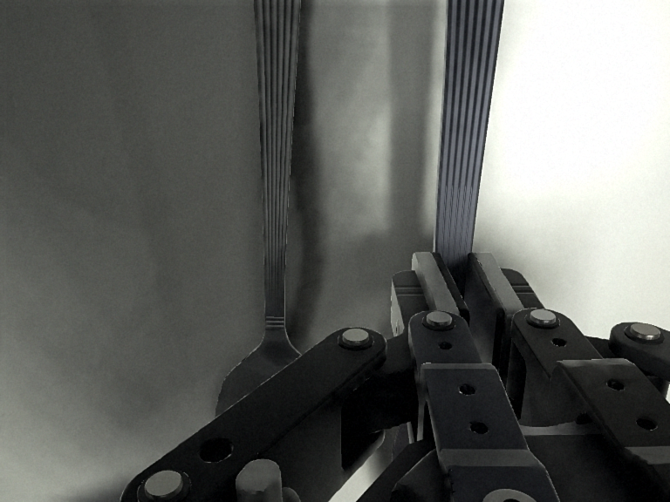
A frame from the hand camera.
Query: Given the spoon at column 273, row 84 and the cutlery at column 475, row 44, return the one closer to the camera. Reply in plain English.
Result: The cutlery sits closer.
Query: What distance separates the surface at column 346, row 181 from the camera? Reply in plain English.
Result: 0.184 m, roughly.
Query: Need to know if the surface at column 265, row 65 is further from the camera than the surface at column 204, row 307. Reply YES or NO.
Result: NO.
